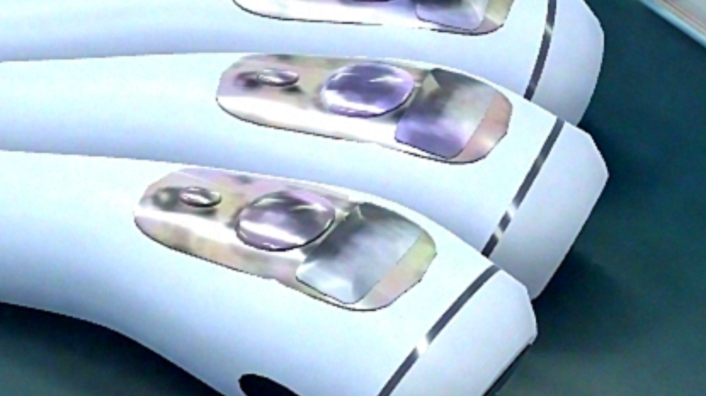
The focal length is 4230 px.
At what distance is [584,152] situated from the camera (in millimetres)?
1116

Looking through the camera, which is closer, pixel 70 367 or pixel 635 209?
pixel 70 367

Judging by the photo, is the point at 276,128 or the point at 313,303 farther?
the point at 276,128

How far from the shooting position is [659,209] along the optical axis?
1.181 metres

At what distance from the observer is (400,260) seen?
3.439 ft

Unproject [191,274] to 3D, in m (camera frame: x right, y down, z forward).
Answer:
(-0.040, 0.019, 1.054)

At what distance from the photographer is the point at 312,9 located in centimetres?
116.6

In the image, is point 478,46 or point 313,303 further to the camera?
point 478,46

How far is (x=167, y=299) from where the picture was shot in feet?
3.462

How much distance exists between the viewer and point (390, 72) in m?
1.121

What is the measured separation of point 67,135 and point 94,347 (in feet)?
0.209

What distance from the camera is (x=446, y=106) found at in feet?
3.644

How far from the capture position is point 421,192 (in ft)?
3.594

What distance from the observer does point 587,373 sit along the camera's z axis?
43.60 inches

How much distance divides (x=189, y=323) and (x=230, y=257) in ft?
0.063

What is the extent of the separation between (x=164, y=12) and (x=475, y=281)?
16.5 cm

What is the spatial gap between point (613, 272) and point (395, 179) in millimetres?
85

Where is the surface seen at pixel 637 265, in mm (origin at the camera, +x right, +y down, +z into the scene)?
(78, 19, 1155)

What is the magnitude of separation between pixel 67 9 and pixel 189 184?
125 millimetres

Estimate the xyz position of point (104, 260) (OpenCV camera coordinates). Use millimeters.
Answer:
(-63, 16, 1069)

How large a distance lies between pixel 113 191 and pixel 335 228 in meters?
0.064
